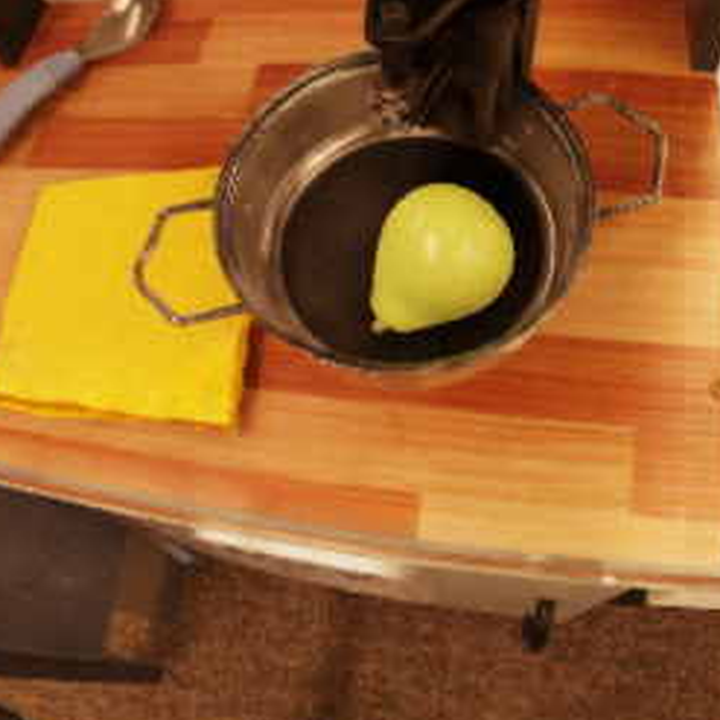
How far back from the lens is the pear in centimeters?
approximately 19.6 centimeters
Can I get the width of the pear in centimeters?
approximately 3.4 centimeters
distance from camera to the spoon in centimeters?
approximately 39.3 centimeters
